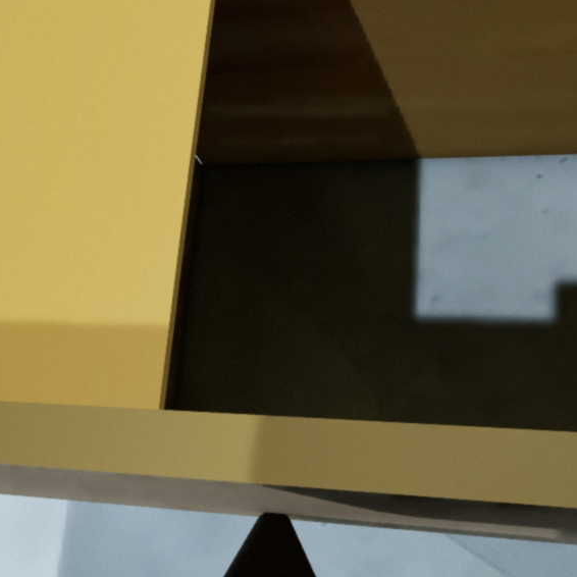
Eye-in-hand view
The depth of the point at column 541, row 341 is 18.7 inches.
The distance between the lens and the point at column 238, row 197 is 22.2 inches.
The estimated depth of the point at column 500, row 406 from the camera is 18.5 inches.
The distance from the camera to the point at column 54, row 73 comes out to 8.9 inches.
Between the point at column 243, row 331 and the point at column 143, row 289, the one that lies farther from the camera is the point at column 243, row 331.
The Euclidean distance from the point at column 500, row 406 to the point at column 171, row 67 measures 13.8 inches.
The segment joining the point at column 238, row 197 and the point at column 54, row 73 has a length of 13.3 inches.
From the lens, the point at column 171, row 67 is about 8.6 inches away.
